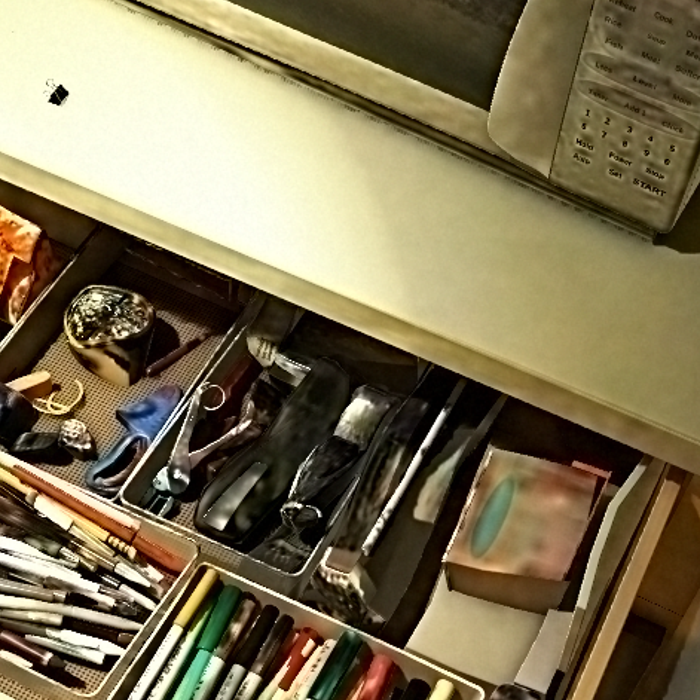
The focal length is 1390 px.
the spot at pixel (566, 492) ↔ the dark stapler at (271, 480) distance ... 9 inches
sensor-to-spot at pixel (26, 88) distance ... 42 inches
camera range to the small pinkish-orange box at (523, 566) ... 38 inches
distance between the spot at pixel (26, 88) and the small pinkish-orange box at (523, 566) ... 20 inches
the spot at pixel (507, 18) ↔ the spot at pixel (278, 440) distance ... 14 inches
